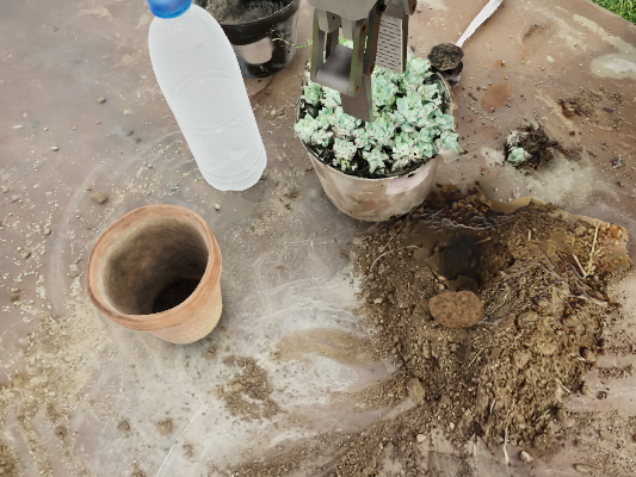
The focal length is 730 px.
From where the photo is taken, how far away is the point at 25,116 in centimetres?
83.8

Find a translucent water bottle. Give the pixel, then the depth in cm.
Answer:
(236, 158), 69.4 cm

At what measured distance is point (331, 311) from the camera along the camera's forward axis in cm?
67.2

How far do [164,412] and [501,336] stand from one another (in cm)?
29.9

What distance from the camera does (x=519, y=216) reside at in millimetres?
691

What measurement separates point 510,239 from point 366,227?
5.38 inches

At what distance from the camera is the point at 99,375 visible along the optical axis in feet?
2.192

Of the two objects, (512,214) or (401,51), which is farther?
(512,214)

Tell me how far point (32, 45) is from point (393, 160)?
526 mm

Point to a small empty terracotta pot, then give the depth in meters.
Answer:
(146,271), 0.667 meters

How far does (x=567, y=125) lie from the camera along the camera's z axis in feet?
2.464

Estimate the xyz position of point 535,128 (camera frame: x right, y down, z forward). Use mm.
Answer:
(226, -115, 752)

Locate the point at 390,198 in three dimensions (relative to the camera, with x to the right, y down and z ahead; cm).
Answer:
(6.6, -3.6, 66.0)

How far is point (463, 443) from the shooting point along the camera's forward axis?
59.5cm

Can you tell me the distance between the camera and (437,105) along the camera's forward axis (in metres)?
0.617

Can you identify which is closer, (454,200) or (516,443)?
(516,443)

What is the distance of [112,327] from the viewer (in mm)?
690

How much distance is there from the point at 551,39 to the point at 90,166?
20.95 inches

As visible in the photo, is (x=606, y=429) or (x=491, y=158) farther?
(x=491, y=158)
